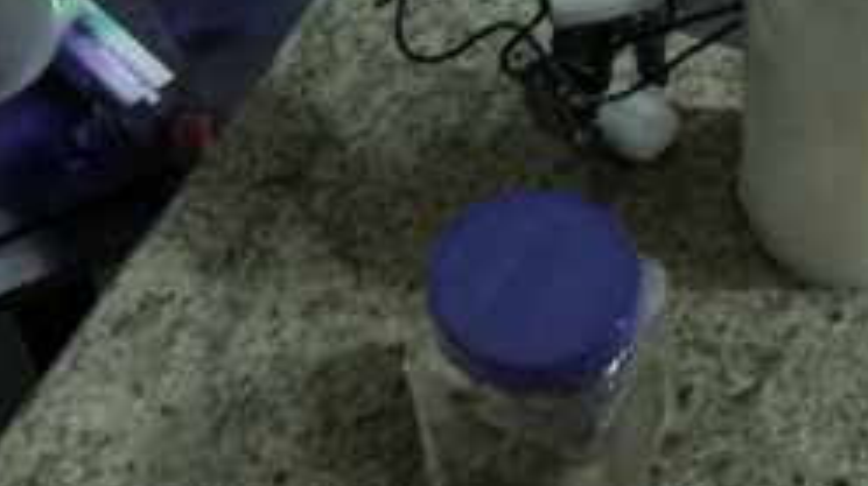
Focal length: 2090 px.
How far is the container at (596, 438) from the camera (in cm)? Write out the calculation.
Physical size: about 14.7 cm
Opposite edges: (423, 442), (674, 388)
Size in the image = sqrt((674 - 423)^2 + (442 - 388)^2) = 257 px
Depth = focal length * physical size / size in the image = 2090 * 14.7 / 257 = 119.5 cm
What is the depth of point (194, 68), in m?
1.727
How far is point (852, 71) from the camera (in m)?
1.132
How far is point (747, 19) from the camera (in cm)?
119.7
